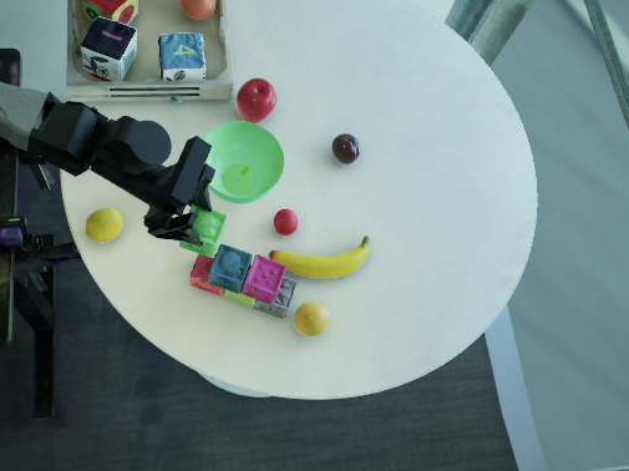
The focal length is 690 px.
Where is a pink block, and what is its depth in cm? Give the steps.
Location: (260, 272)
Edges: (256, 298), (272, 260)
Size in pixels = √((272 − 256)² + (298 − 260)²) = 41 px
Actual size ≈ 7.1 cm
Depth = focal length × actual size / size in pixels = 690 × 7.1 / 41 = 119.5 cm
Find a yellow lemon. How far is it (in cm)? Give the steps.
Location: (107, 228)
Edges: (93, 240), (114, 209)
Size in pixels = √((114 − 93)² + (240 − 209)²) = 37 px
Actual size ≈ 6.2 cm
Depth = focal length × actual size / size in pixels = 690 × 6.2 / 37 = 115.6 cm
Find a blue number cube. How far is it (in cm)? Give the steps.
Location: (181, 64)
Edges: (181, 32), (181, 80)
Size in pixels = 80 − 32 = 48 px
Actual size ≈ 9.1 cm
Depth = focal length × actual size / size in pixels = 690 × 9.1 / 48 = 130.8 cm
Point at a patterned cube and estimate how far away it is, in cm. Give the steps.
Location: (118, 44)
Edges: (91, 75), (122, 23)
Size in pixels = √((122 − 91)² + (75 − 23)²) = 61 px
Actual size ≈ 11.7 cm
Depth = focal length × actual size / size in pixels = 690 × 11.7 / 61 = 132.3 cm
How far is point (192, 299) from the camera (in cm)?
118.5
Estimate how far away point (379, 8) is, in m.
1.504
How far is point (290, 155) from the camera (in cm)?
132.6
